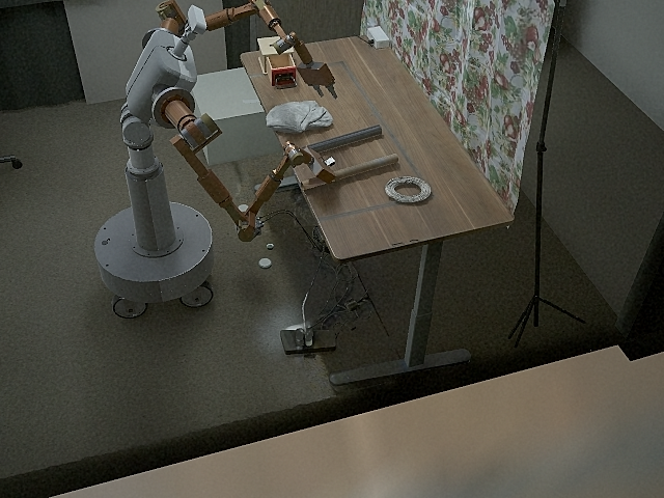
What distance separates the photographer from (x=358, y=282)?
13.157 ft

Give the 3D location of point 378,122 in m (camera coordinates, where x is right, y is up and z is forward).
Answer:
(0.204, 0.557, 3.508)

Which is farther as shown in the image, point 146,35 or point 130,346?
point 130,346

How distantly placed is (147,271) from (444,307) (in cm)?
143.5

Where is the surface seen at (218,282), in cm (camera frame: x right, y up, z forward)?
(-57.1, -16.9, 398.5)

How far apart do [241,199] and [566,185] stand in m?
1.88

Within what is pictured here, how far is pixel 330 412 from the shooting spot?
345.8 cm

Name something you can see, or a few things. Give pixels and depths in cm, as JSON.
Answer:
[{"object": "shiny dark grey cylinder", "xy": [330, 144], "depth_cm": 333.1}, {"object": "drawer", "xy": [285, 63], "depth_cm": 375.8}, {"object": "wrinkled grey cloth", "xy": [295, 120], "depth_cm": 341.4}, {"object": "coiled cord", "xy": [405, 180], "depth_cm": 320.5}, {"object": "long mottled tube", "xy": [364, 167], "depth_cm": 322.1}, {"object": "white box", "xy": [382, 40], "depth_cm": 392.5}]

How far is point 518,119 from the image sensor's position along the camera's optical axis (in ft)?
9.63

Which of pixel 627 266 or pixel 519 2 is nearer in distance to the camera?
pixel 519 2

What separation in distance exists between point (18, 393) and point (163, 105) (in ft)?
4.91

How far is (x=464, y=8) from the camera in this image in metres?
3.18

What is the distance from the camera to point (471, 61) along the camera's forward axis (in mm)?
3146

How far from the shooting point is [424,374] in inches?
142.43

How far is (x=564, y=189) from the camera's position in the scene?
457.8 cm

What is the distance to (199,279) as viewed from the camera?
3.69 m

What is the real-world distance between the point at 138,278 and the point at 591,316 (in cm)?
217.4
